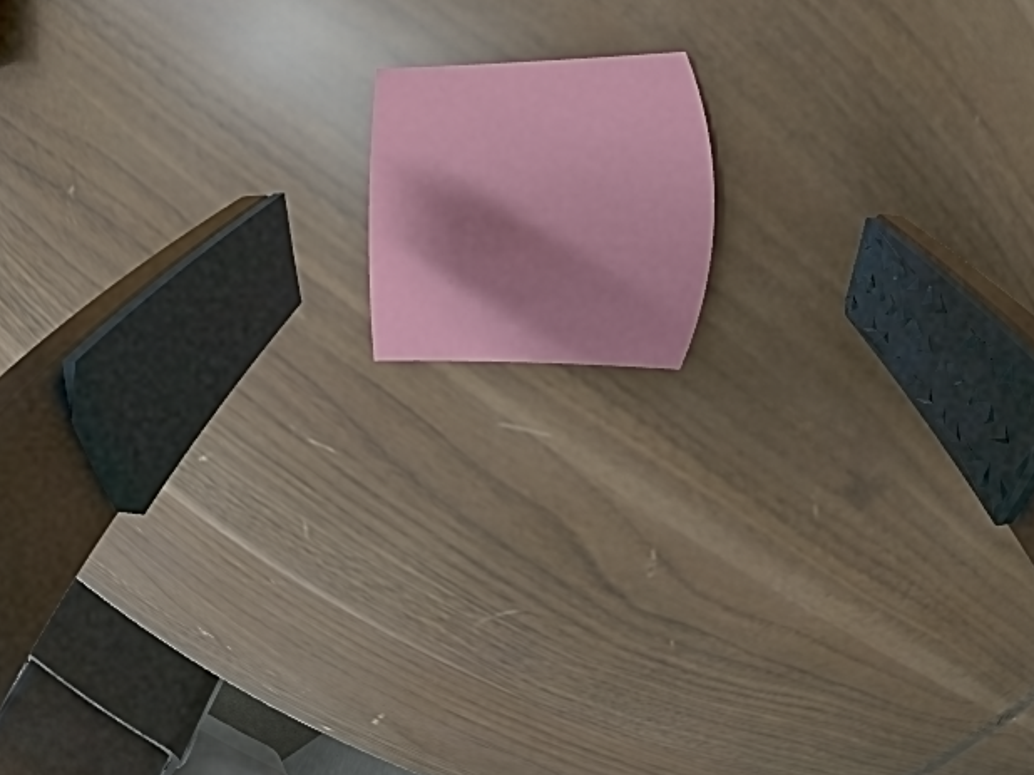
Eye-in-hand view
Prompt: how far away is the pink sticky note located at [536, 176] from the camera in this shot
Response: 12.7 cm

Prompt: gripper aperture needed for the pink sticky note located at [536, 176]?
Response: 7.8 cm

